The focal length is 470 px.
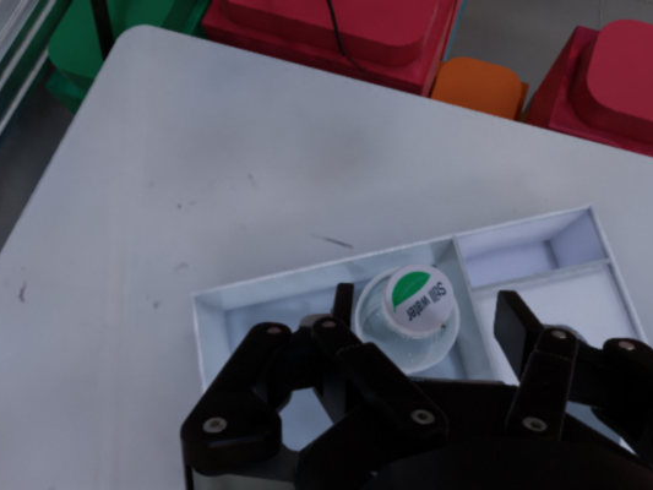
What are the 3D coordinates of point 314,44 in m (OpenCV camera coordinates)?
(-0.015, -0.254, 0.593)

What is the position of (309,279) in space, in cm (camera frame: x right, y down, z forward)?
(-1.3, 2.7, 36.4)

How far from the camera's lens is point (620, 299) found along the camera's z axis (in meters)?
0.32

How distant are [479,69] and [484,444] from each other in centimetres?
72.1

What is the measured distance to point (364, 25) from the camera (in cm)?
55.3

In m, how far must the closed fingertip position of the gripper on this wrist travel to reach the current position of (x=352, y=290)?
0.04

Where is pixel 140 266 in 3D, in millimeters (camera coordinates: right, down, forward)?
(-169, 20, 428)

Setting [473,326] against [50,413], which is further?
[50,413]

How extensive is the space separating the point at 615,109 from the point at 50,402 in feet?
2.04

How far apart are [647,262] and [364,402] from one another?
0.38m

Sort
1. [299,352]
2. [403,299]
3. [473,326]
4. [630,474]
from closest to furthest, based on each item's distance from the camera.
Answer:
1. [630,474]
2. [299,352]
3. [403,299]
4. [473,326]

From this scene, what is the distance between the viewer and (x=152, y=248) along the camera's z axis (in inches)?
17.00

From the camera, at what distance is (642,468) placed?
75 mm

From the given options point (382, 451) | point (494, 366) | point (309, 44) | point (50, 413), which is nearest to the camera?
point (382, 451)

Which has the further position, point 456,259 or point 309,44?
point 309,44

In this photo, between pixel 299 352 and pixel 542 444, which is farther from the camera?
pixel 299 352

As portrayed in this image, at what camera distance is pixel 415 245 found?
0.34 metres

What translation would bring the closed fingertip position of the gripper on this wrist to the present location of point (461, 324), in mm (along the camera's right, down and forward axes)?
(61, 35, 152)

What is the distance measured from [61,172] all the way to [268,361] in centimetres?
41.3

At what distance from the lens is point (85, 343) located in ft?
1.35

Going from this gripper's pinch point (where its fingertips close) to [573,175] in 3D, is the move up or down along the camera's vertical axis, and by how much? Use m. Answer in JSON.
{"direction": "up", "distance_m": 0.090}

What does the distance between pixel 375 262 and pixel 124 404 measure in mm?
242

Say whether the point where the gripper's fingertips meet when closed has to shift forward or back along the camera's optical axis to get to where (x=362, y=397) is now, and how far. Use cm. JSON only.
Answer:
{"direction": "back", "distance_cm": 6.9}

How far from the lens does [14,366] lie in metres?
0.41

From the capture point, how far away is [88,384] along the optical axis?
40.1 centimetres

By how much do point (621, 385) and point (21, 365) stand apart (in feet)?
1.47

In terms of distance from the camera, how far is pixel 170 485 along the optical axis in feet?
1.23
